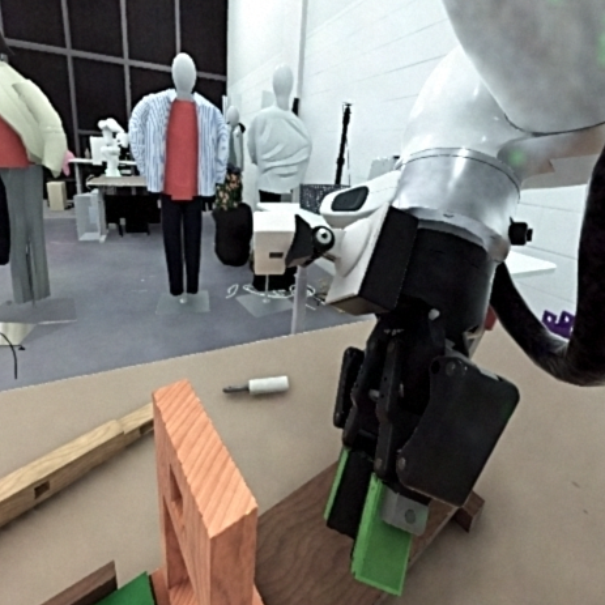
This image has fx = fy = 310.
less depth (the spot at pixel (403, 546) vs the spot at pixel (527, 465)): the spot at pixel (403, 546)
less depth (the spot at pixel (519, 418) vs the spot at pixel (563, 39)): the spot at pixel (563, 39)
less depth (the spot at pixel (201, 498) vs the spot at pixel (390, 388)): the spot at pixel (201, 498)
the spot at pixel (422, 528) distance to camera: 0.164 meters
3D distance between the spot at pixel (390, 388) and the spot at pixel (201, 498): 0.103 meters
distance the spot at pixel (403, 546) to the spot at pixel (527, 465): 0.252 meters
